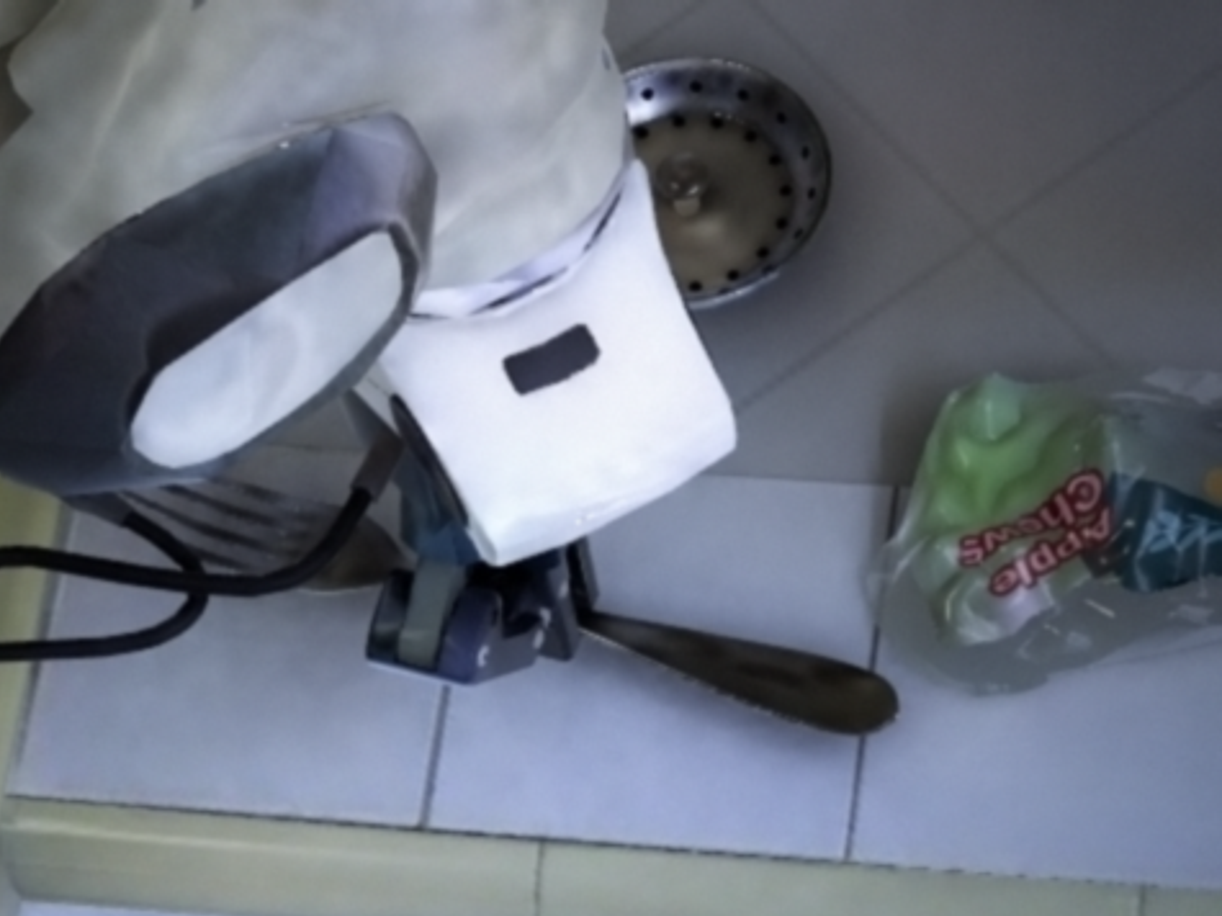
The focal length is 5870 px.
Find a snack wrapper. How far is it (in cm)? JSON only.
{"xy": [1058, 510], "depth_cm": 147.7}
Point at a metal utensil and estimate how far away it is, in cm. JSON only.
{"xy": [757, 683], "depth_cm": 147.4}
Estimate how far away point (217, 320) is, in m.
1.187
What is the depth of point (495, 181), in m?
1.249
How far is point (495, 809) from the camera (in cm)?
149.1
